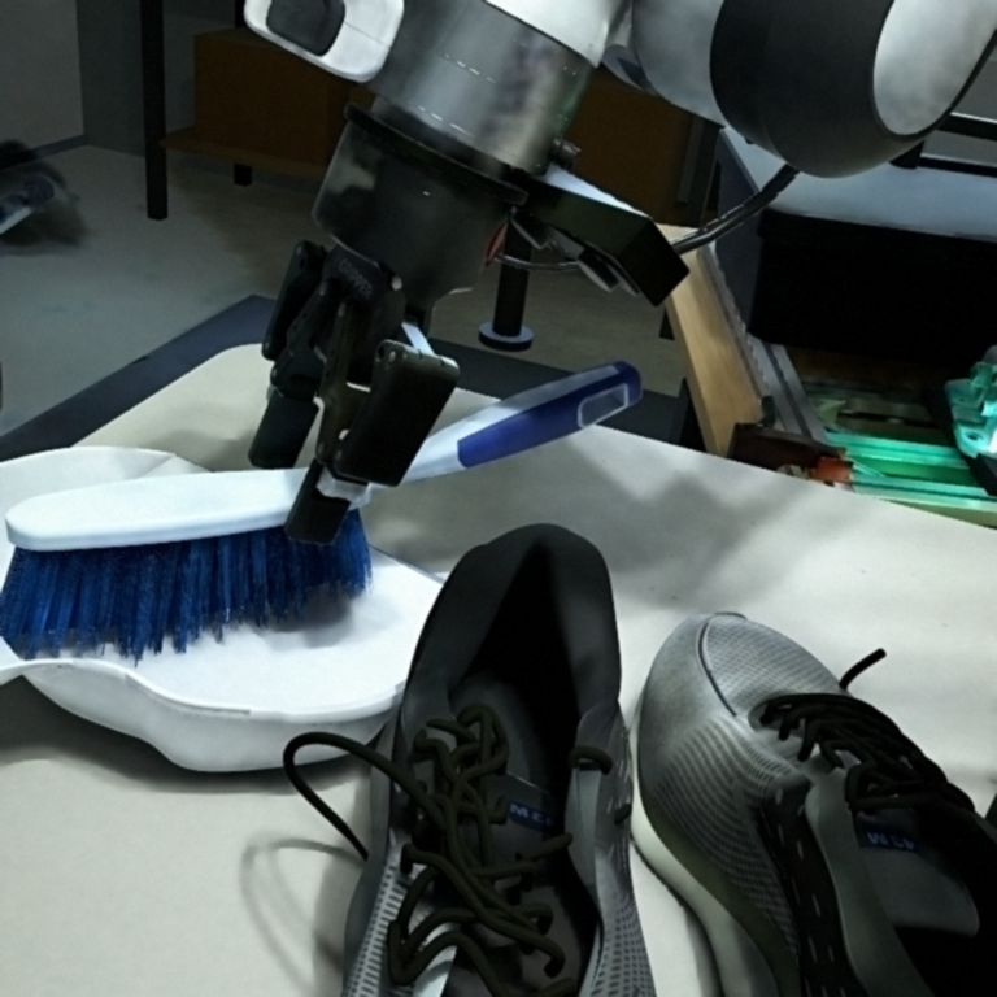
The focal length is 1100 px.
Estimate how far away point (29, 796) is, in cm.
41.2
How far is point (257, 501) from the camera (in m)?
0.478
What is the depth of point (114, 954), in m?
0.361
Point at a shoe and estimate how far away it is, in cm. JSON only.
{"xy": [451, 812], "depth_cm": 29.6}
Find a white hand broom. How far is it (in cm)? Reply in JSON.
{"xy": [225, 543], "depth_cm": 47.9}
